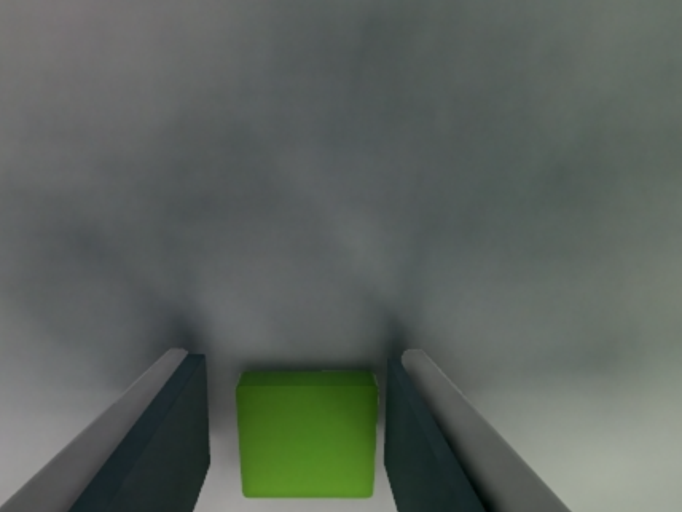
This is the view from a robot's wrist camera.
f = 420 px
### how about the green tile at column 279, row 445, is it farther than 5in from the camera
nope

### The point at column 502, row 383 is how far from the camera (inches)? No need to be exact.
It's about 3in away.

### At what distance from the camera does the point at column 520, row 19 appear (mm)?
Its depth is about 66mm.

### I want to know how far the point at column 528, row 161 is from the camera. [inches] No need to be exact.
I'd estimate 3in.

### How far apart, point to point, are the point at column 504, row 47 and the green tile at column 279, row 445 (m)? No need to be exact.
Roughly 0.08m.

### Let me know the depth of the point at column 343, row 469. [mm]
Around 79mm.

